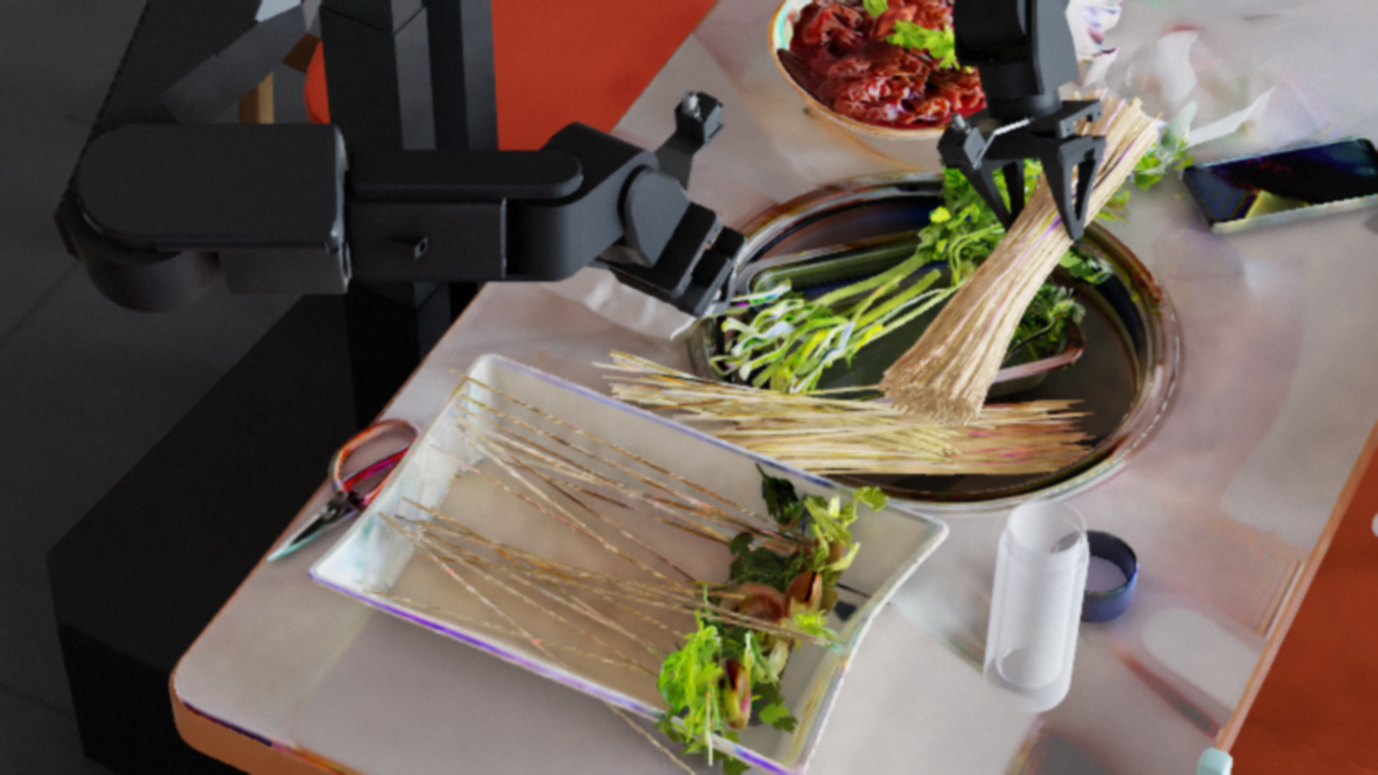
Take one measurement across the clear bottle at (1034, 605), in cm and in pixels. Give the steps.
Real size: about 6.1 cm
Edge pixels: (992, 600), (1080, 611)
Size in the image = sqrt((1080 - 992)^2 + (611 - 600)^2) = 89 px
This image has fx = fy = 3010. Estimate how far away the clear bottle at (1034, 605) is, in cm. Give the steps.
Distance = focal length * real size / size in the image = 3010 * 6.1 / 89 = 206.3 cm
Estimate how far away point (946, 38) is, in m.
2.581
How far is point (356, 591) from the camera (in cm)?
214.3
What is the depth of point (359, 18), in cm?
245.1
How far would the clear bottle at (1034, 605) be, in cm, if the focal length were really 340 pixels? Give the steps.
Distance = focal length * real size / size in the image = 340 * 6.1 / 89 = 23.3 cm
